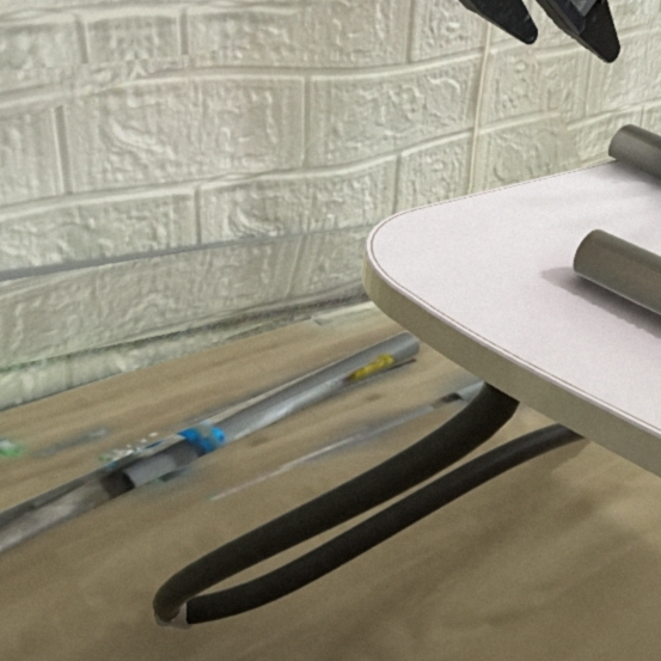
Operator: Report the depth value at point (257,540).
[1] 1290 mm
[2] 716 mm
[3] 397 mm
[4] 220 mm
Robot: 3
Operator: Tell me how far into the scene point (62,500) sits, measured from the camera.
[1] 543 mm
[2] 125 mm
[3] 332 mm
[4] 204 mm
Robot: 1
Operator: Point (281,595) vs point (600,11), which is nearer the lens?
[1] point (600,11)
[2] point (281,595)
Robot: 1
